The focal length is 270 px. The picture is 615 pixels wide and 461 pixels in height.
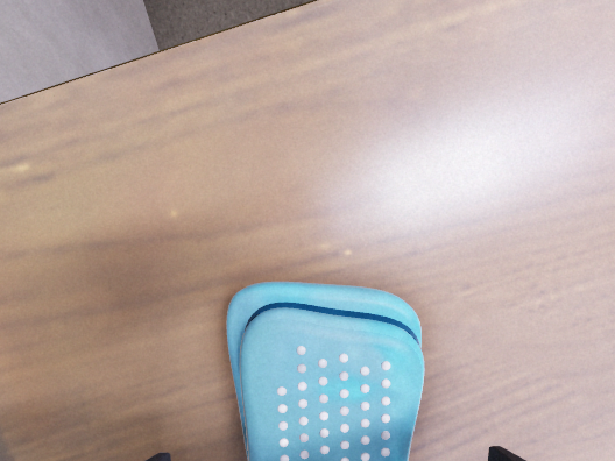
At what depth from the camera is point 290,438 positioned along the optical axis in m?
0.077

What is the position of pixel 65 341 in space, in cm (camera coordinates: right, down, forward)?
(-9.2, 4.5, 11.0)

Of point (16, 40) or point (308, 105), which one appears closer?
point (308, 105)

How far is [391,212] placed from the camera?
0.326 ft

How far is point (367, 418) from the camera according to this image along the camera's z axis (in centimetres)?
7.5

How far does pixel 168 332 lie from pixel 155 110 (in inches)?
3.19

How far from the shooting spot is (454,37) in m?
0.099

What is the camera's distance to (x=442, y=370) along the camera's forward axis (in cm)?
9.6

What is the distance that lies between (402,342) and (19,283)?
0.465ft

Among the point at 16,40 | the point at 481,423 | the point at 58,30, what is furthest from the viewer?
the point at 58,30

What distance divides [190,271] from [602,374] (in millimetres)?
164

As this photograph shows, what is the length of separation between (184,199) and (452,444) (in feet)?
0.463

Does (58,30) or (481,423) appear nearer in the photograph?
(481,423)

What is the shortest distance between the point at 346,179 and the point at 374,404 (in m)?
0.075

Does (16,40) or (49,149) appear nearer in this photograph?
(49,149)

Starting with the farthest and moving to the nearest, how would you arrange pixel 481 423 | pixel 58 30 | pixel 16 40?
pixel 58 30 > pixel 16 40 > pixel 481 423

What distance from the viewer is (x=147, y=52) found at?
3.075 feet

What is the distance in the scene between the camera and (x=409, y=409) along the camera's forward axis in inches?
2.90

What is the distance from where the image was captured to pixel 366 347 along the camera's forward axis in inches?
2.97

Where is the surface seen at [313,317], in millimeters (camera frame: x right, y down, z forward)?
(3, 28, 80)

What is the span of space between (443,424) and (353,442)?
4.7 centimetres

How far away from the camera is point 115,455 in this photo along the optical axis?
4.21 inches

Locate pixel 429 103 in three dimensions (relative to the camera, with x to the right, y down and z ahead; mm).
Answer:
(44, -43, 99)
